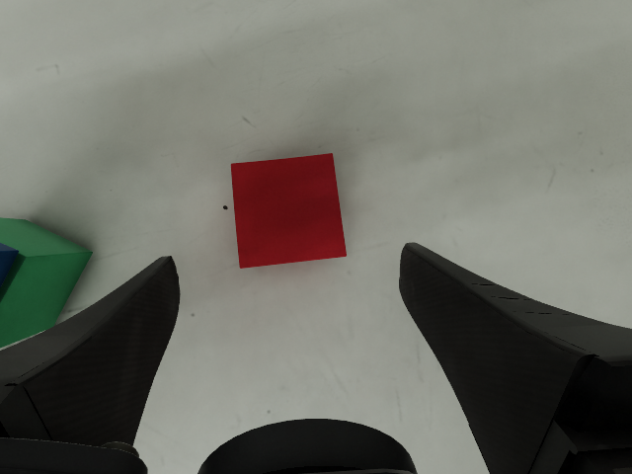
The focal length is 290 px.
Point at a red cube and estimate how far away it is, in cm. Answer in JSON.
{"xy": [300, 224], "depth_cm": 13.8}
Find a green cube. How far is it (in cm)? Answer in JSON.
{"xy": [22, 300], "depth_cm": 14.5}
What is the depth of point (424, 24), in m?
0.21
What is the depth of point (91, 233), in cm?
18.7
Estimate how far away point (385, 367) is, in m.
0.18
